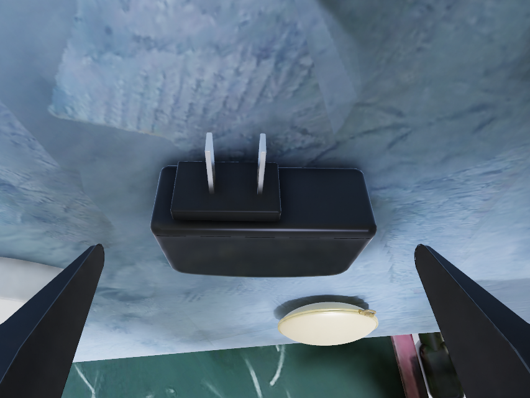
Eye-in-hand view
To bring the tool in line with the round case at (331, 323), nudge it right.
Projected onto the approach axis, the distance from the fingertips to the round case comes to 3.6 cm.
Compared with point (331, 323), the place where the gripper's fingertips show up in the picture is higher.
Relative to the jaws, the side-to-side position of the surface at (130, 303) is 7.1 cm to the left.
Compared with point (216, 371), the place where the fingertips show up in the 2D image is higher.
